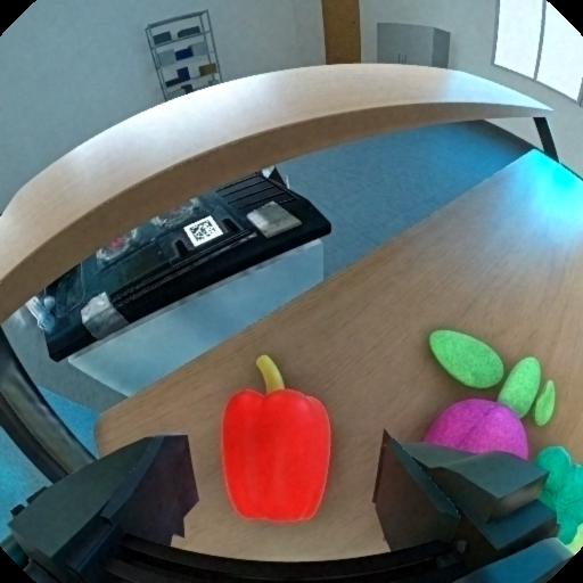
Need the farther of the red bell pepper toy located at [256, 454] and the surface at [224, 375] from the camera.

the surface at [224, 375]

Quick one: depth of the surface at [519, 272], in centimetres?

roughly 16.6 cm

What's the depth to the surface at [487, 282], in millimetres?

roughly 164 mm

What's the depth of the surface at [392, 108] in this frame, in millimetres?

roughly 117 mm

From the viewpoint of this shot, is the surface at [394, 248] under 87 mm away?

no

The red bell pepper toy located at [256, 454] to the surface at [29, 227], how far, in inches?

roughly 6.0 in

